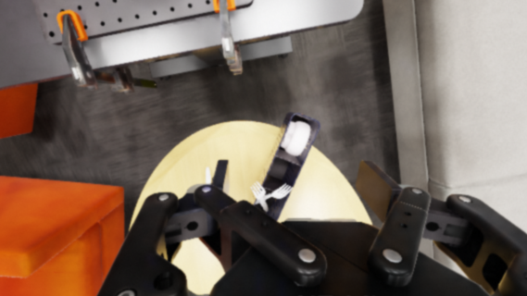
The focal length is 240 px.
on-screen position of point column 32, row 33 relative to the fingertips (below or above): Above.
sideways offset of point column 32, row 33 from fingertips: 34.9 cm to the left.
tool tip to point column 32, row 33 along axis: 23.8 cm.
